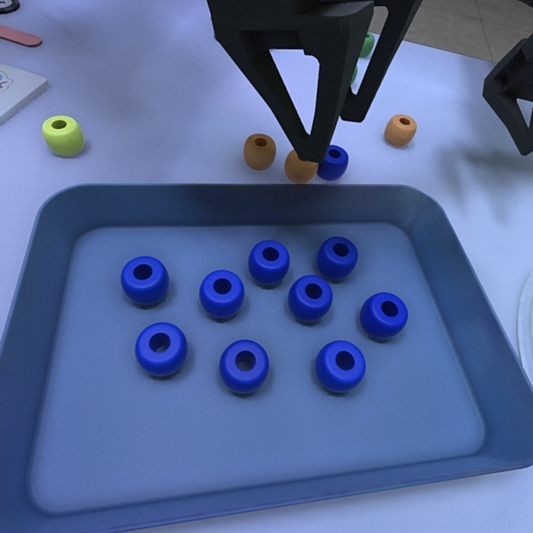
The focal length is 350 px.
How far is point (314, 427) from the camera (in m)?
0.195
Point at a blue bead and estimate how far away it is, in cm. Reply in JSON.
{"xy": [218, 289], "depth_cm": 22.4}
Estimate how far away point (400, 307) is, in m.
0.219
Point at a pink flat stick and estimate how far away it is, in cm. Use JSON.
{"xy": [30, 40], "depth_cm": 35.7}
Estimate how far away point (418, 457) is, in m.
0.194
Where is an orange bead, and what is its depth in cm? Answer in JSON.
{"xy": [262, 153], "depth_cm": 28.5}
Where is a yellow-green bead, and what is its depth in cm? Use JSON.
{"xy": [62, 133], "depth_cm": 26.7}
